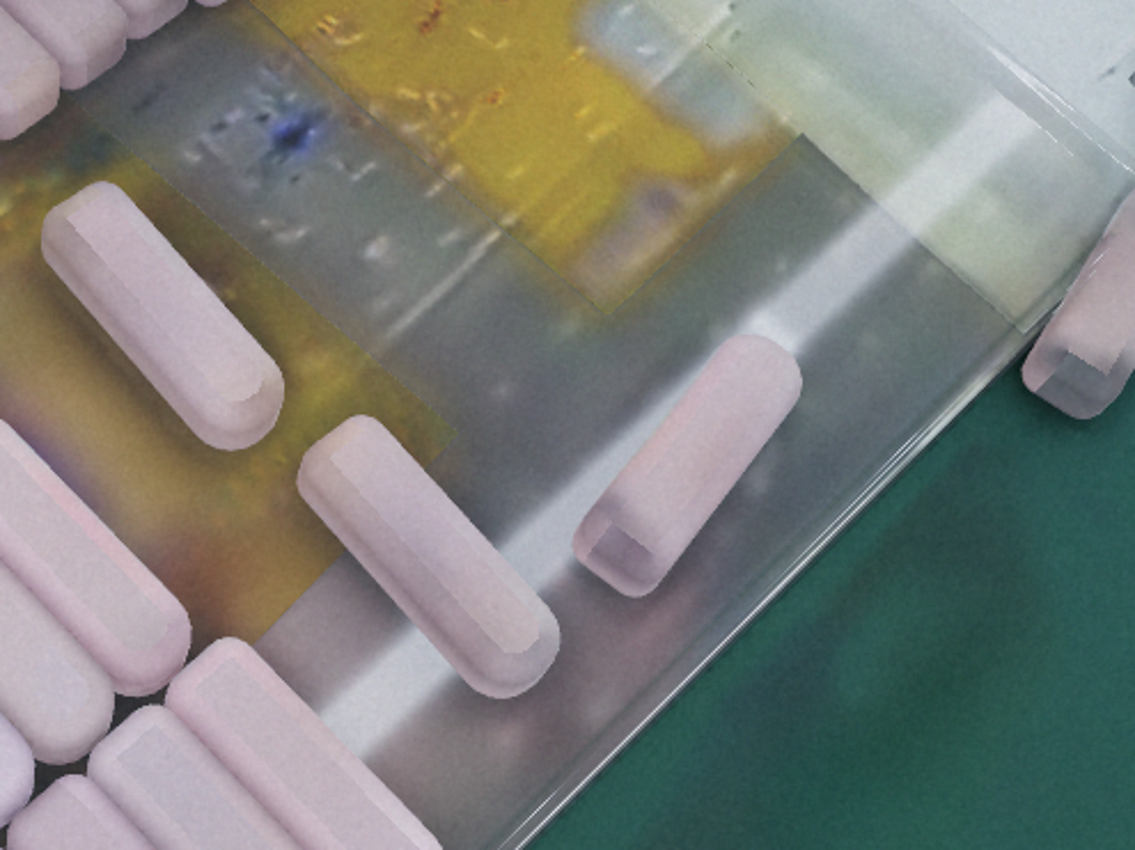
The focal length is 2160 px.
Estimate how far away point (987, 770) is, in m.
0.676
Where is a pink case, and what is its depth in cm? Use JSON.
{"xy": [462, 576], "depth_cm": 63.9}
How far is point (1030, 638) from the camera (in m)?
0.697
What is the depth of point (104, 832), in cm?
59.4
